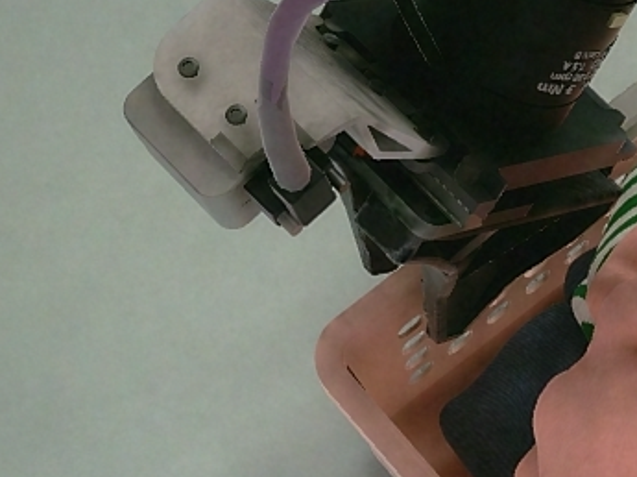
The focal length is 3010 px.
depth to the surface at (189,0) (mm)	1079
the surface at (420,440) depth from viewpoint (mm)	1009
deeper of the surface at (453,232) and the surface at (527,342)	surface at (527,342)
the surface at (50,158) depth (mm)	1058
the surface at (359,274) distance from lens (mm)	1036
